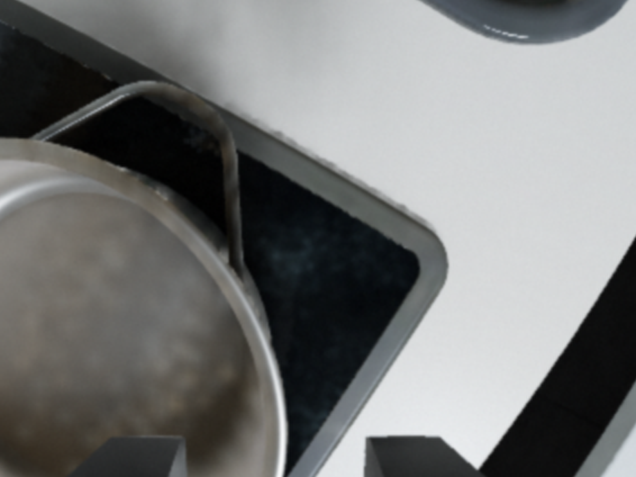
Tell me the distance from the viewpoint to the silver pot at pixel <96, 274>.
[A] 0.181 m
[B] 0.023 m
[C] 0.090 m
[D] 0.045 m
[A]
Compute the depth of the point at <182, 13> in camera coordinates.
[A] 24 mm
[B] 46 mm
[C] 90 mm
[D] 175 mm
[D]
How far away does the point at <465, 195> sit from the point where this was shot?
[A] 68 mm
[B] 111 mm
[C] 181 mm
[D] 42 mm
[C]
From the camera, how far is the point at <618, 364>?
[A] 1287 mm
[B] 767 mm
[B]
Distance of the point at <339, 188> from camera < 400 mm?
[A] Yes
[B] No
[A]
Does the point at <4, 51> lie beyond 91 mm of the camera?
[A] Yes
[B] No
[A]
